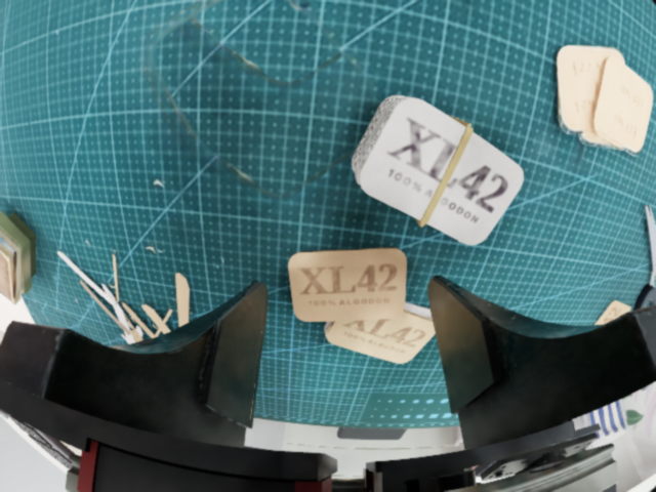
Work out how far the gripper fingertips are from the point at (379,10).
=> 11.6 cm
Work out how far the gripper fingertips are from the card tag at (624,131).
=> 17.2 cm
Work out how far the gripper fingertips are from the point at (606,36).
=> 18.6 cm
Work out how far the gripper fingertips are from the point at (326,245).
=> 2.0 cm
